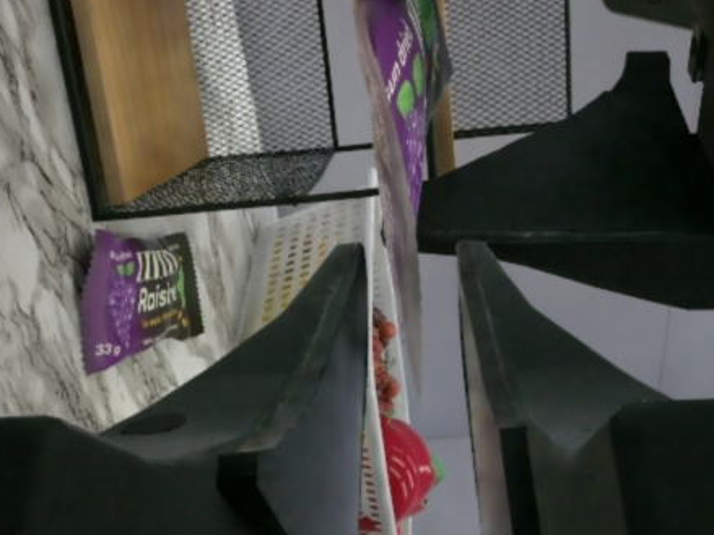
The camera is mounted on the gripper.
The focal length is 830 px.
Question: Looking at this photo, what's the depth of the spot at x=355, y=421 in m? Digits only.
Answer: 0.126

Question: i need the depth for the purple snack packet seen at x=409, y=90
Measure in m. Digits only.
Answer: 0.141

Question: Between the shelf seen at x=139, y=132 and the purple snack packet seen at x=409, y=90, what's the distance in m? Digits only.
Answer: 0.301

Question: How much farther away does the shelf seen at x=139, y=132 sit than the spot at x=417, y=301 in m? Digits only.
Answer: 0.278

